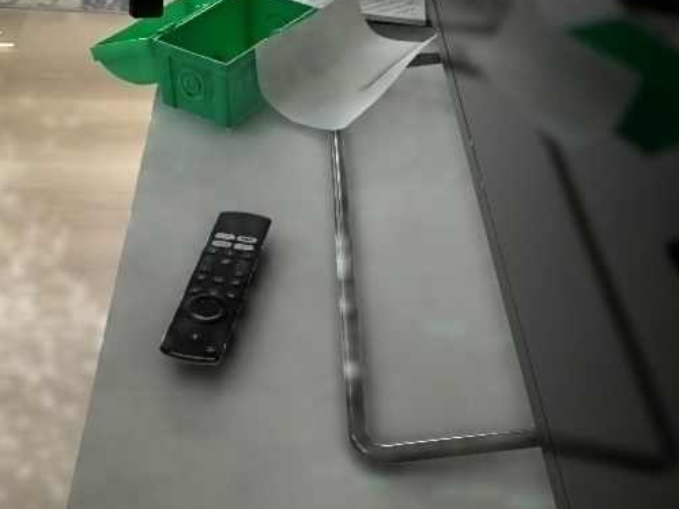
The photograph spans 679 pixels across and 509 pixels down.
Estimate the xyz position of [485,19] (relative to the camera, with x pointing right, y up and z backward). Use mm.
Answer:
(107, 173, -761)

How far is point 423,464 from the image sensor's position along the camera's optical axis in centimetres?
60.2

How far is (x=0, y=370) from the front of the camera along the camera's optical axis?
1482 mm

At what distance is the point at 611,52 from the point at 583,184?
69 millimetres

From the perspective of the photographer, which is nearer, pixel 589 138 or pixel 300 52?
pixel 589 138

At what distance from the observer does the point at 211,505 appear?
570 millimetres

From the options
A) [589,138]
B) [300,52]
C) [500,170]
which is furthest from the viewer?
[300,52]

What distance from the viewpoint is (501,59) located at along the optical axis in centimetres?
70.6

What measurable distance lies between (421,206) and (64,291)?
0.96m

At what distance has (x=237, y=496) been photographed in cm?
57.6

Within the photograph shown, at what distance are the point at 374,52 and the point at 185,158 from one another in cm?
22.3

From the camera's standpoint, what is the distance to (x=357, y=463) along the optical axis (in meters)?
0.60

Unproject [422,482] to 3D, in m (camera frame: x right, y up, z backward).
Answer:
(0.047, -0.130, -0.591)

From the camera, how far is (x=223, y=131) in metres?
0.88

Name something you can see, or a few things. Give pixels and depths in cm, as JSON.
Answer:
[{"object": "white paper", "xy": [315, 87], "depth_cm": 91.0}, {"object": "black remote control", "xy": [215, 294], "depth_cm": 67.8}, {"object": "green box", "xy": [240, 18], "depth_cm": 96.0}]

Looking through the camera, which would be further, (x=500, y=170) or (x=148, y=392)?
(x=500, y=170)

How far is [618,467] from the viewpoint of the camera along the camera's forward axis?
1.499 feet

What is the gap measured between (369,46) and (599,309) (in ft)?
1.73
